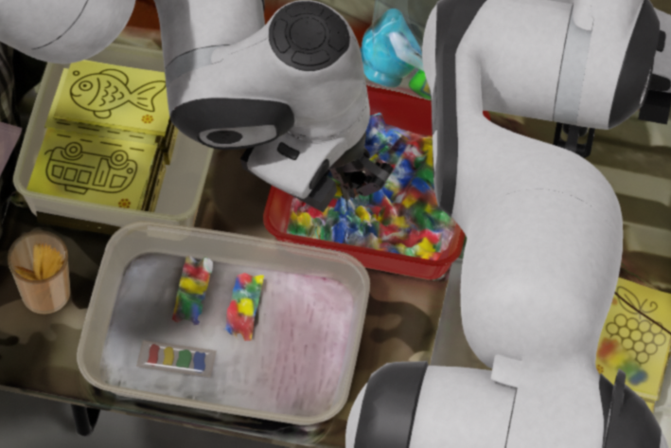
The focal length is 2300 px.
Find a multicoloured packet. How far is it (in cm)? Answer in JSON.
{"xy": [248, 296], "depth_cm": 233.0}
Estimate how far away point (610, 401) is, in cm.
153.9
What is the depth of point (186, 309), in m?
2.327
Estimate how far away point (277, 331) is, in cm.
231.7
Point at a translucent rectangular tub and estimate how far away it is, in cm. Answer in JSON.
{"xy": [109, 273], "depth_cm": 233.3}
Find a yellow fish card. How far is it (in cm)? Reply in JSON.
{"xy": [97, 91], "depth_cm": 243.1}
